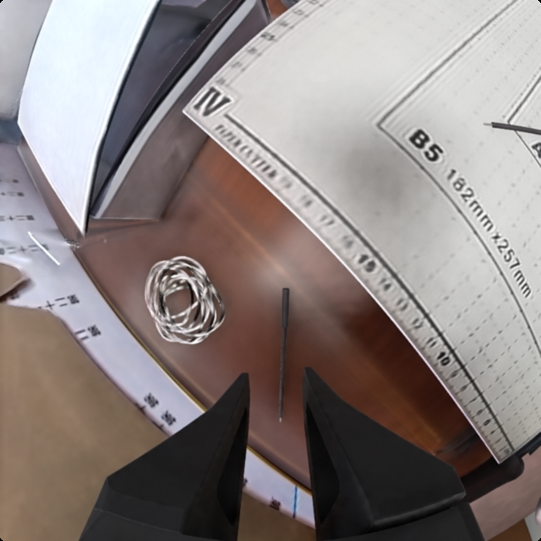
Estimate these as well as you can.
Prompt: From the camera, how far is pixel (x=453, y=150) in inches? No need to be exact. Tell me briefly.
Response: Pixel (x=453, y=150) sits about 3 in away.

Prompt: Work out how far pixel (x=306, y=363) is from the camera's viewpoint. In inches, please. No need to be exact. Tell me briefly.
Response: That's 6 in.

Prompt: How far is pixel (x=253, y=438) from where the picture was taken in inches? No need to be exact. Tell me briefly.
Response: It's about 7 in away.

